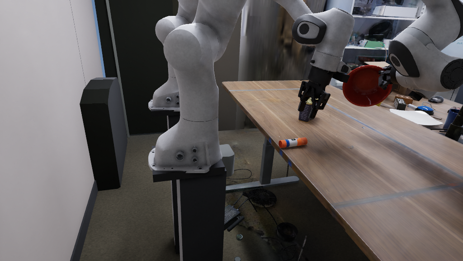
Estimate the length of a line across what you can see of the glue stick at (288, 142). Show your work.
True size ≈ 8.3 cm
Edges: (278, 144), (301, 141)
Size in the image = √((301 − 278)² + (144 − 141)²) = 23 px
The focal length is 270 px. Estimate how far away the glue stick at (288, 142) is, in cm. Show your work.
Depth = focal length × true size / size in the image = 270 × 8.3 / 23 = 97.4 cm
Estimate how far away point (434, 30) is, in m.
0.619
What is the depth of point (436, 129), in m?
1.209
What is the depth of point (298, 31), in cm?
85.0
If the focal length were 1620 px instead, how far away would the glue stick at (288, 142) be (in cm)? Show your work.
Depth = focal length × true size / size in the image = 1620 × 8.3 / 23 = 584.6 cm
